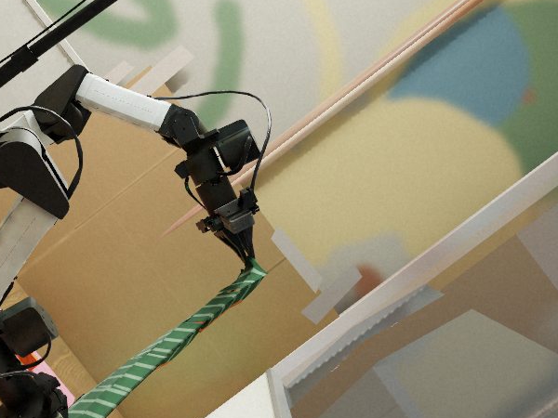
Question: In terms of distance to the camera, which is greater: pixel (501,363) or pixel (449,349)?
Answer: pixel (449,349)

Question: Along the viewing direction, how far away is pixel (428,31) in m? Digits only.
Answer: 2.19

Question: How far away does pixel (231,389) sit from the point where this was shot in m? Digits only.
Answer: 2.19

